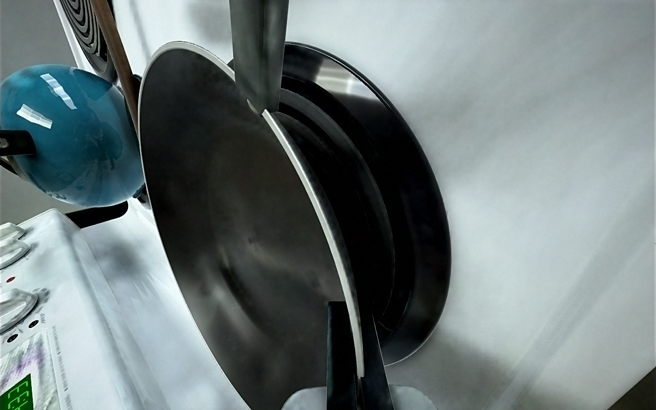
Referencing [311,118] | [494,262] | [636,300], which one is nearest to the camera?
[636,300]

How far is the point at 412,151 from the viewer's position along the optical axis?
0.095 meters

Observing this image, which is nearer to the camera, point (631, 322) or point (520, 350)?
point (631, 322)

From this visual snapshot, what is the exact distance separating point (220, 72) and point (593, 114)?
11.5 centimetres

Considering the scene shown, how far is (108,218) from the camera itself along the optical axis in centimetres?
78.5

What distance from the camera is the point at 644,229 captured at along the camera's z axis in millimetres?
63

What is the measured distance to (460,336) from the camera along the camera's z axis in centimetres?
11.3

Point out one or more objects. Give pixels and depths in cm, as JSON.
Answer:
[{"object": "black frying pan", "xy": [225, 263], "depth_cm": 19.2}, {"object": "stove knob", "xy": [15, 247], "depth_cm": 34.8}, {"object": "brown wooden utensil", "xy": [100, 7], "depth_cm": 20.0}]

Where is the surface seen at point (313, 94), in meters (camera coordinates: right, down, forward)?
(-0.008, -0.061, 0.122)

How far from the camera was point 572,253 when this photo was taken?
7.7 cm

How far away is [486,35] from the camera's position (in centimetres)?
7.4

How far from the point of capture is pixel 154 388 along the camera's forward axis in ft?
0.739

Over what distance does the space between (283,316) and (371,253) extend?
0.078 m

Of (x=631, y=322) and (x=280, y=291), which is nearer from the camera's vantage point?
(x=631, y=322)

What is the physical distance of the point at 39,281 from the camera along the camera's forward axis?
303 mm

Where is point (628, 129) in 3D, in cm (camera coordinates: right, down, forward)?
(8.4, -2.1, 6.2)

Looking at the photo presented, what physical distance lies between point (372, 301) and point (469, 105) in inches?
4.70

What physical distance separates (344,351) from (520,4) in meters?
0.116
